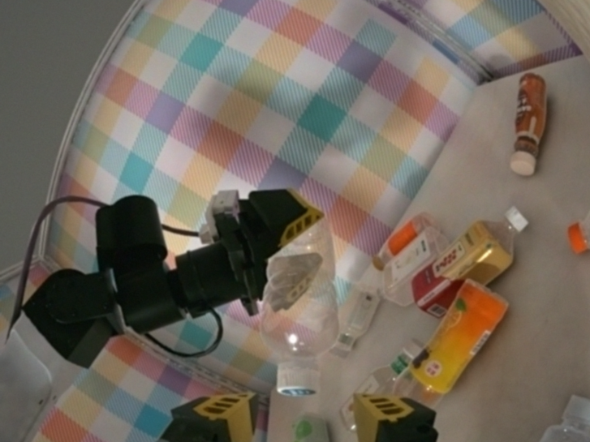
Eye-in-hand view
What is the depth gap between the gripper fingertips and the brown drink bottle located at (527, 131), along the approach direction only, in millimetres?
137 millimetres

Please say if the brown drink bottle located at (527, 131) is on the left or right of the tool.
Right

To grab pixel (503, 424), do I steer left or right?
Right

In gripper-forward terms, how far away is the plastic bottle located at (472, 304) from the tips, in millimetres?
98 millimetres

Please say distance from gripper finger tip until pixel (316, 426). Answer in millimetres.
360 millimetres

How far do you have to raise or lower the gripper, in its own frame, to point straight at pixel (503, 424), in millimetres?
Down 89 millimetres

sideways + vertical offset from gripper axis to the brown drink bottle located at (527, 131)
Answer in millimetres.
Right 320 millimetres; up 250 millimetres

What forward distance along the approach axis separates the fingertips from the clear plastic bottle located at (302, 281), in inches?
2.0 inches

